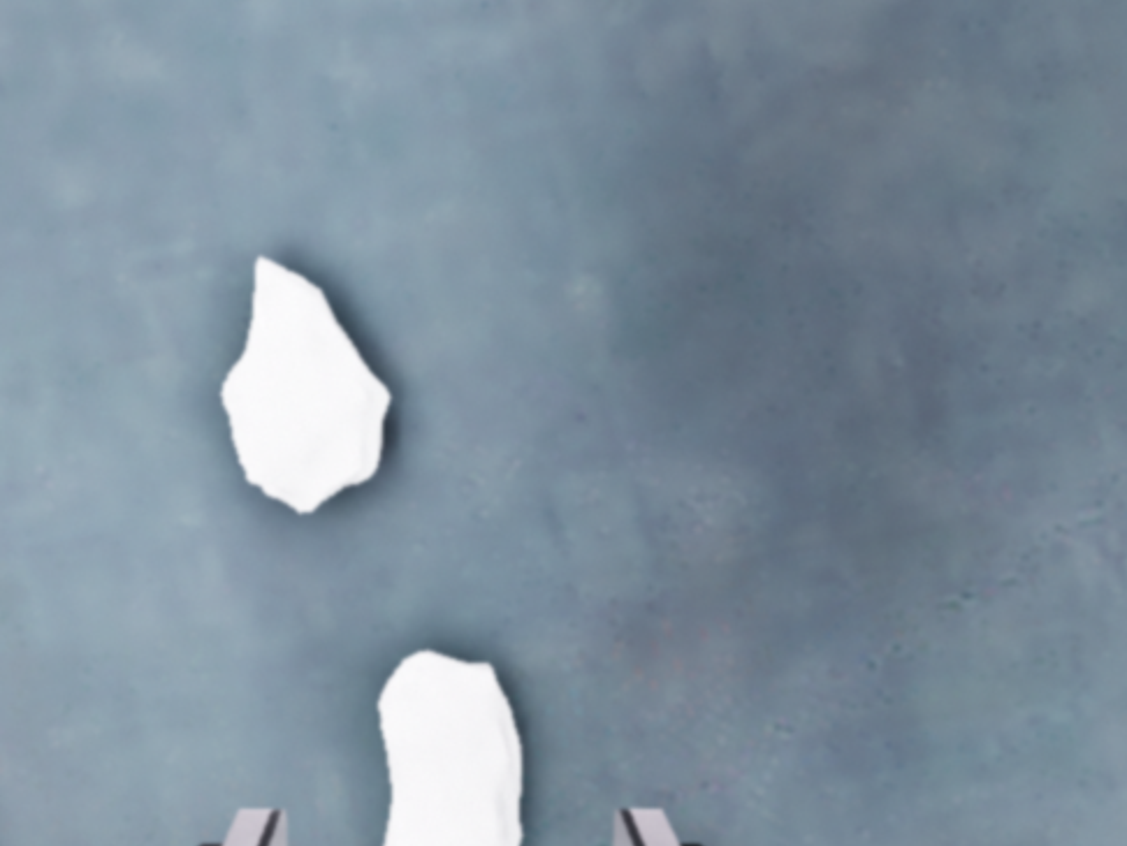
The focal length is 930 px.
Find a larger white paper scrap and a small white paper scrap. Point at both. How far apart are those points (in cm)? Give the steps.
Larger white paper scrap: at (469, 745), depth ~ 17.1 cm
Small white paper scrap: at (335, 425), depth ~ 16.8 cm
Offset across the image ~ 6.4 cm
Depth offset = 17.1 - 16.8 = 0.3 cm
Total distance = sqrt(offset across the image**2 + depth offset**2) = sqrt(6.4**2 + 0.3**2) = 6.4 cm
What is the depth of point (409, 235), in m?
0.180
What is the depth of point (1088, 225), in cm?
18.0
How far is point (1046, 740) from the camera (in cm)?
18.7
